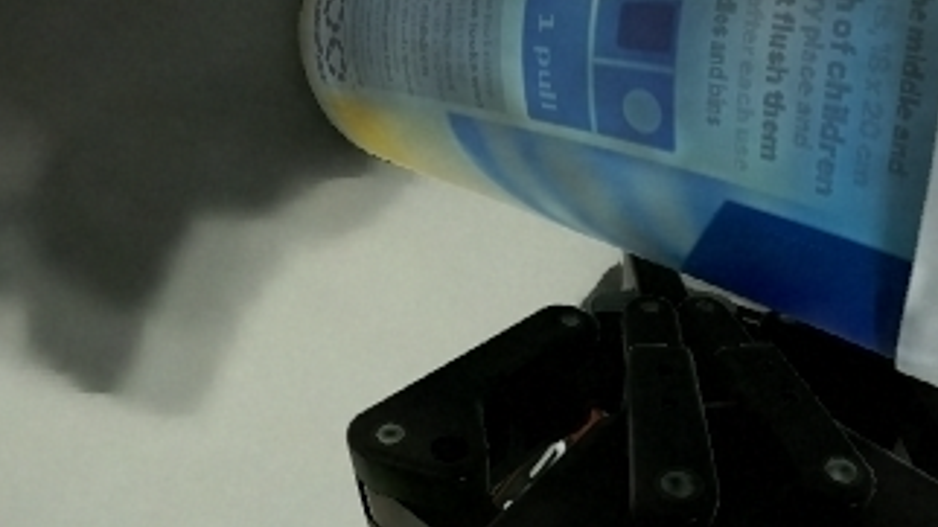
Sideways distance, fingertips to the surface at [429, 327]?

3.1 inches to the left

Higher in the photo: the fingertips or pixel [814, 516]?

the fingertips

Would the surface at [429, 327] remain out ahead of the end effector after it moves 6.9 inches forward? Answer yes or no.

no

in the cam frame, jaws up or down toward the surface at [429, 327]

down

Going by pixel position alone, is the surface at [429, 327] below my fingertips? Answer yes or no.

yes

